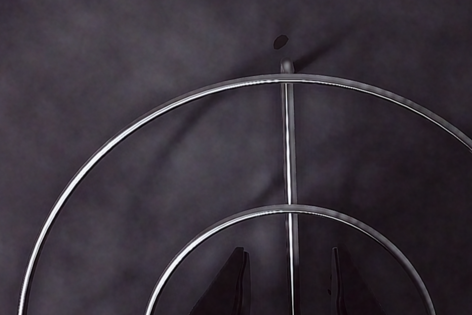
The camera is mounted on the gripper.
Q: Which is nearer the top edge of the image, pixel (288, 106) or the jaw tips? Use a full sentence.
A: Pixel (288, 106) is closer to the top edge than the jaw tips.
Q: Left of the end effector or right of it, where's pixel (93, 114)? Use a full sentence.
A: For alignment with pixel (93, 114), the direction of travel is left.
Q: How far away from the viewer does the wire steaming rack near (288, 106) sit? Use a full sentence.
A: In this image, the depth of the wire steaming rack is roughly 126 mm.
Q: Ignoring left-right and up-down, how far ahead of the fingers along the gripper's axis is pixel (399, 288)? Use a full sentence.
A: In the pointing direction, the distance still to close between the jaws and pixel (399, 288) is 12 mm.
